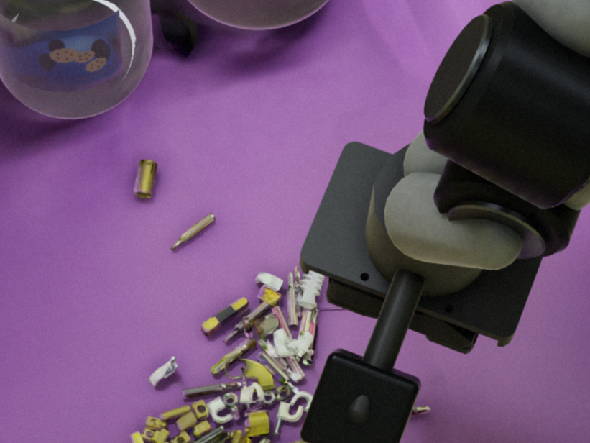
**Question:** At what distance from the camera does the yellow black bar at (218,321) appear?
**Answer:** About 116.4 centimetres.

**Question:** What's the depth of the spot at (339,254) in this frame?
**Answer:** The camera is 100.4 centimetres from the spot at (339,254).

**Question:** please estimate depth for the spot at (547,137)
**Answer:** Somewhere near 83.3 centimetres.

**Question:** How far is the spot at (440,342) to the yellow black bar at (218,321)?
**Answer:** My estimate is 17.8 centimetres.

**Question:** Tell me the distance from the viewpoint to the spot at (195,225).
**Answer:** 118.8 centimetres, roughly.

**Question:** Range to the spot at (558,32)?
**Answer:** Its depth is about 83.9 centimetres.

**Question:** How far is the spot at (365,234) from me, looking through this camera?
**Answer:** Maybe 100.7 centimetres.

**Question:** How much distance separates the camera from the spot at (440,342)?
**Answer:** About 102.2 centimetres from the camera.

